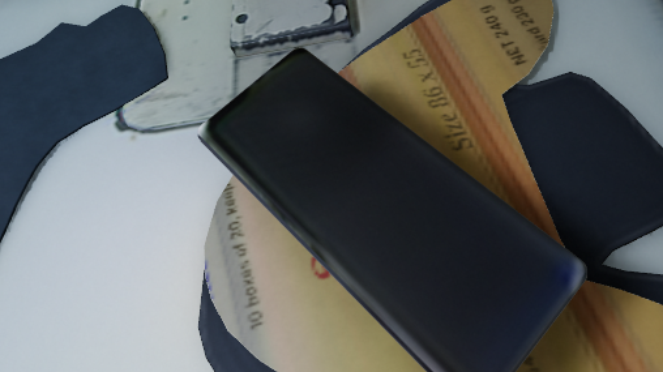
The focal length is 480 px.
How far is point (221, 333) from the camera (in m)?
0.19
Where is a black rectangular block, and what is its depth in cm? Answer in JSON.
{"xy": [373, 187], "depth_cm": 15.3}
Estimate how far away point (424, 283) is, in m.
0.14
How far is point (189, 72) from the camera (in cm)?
25.8
